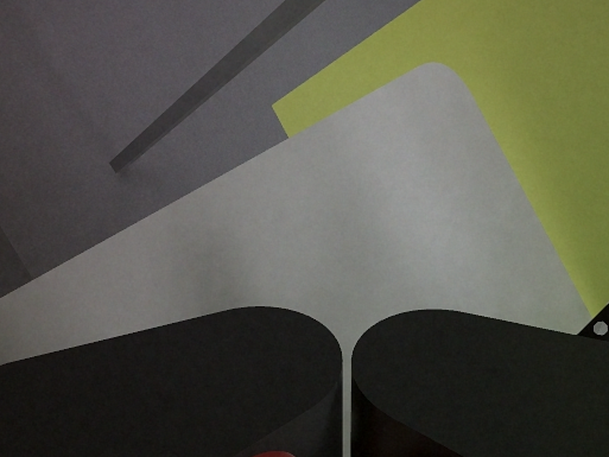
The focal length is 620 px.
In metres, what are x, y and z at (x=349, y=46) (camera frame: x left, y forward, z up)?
(-0.102, 1.394, 0.409)

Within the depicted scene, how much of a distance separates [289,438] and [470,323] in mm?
32

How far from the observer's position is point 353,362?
82 millimetres

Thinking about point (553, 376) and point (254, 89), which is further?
point (254, 89)

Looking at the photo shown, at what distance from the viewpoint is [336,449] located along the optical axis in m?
0.084

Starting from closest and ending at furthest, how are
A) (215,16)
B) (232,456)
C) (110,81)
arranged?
(232,456) → (110,81) → (215,16)

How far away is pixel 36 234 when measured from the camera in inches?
36.50

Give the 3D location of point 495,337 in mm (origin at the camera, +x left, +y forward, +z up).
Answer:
(-27, 86, -15)

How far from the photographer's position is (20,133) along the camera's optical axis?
37.27 inches

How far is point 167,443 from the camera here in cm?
7.1

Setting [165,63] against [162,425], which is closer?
[162,425]

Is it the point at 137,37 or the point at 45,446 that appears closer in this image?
the point at 45,446

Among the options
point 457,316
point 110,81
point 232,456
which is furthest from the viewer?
point 110,81

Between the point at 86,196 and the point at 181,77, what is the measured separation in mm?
290

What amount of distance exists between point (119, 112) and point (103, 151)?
7.7cm

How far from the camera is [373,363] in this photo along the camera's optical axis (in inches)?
3.22

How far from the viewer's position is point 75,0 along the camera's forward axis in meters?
1.043

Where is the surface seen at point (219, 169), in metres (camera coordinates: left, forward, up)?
(0.154, 1.129, 0.107)

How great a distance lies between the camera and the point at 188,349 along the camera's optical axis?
0.282ft

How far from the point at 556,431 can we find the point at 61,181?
985 millimetres

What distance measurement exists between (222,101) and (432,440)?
3.738 feet

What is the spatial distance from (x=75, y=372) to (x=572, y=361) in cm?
6.6

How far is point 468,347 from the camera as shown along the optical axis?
0.084 meters
